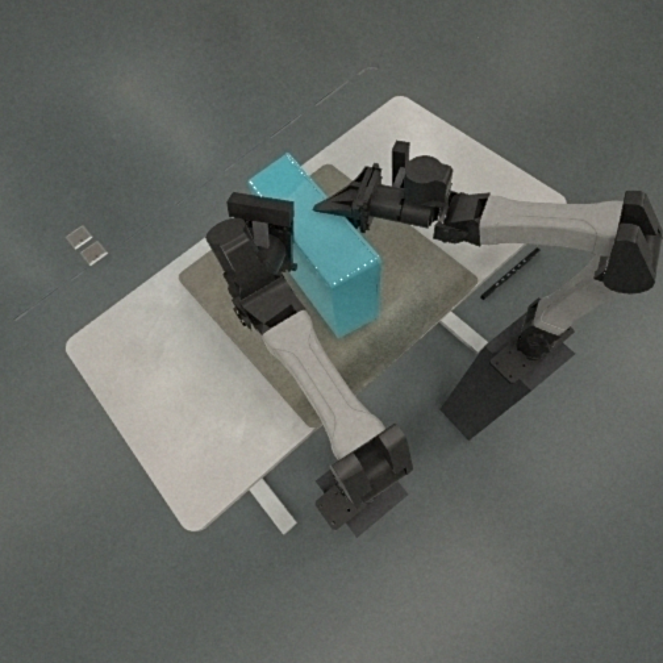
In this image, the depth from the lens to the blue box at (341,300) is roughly 0.8 m.
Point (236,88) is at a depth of 2.4 m.
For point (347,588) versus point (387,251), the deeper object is point (347,588).
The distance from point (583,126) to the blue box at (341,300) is 1.9 m.
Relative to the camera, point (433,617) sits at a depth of 1.4 m.
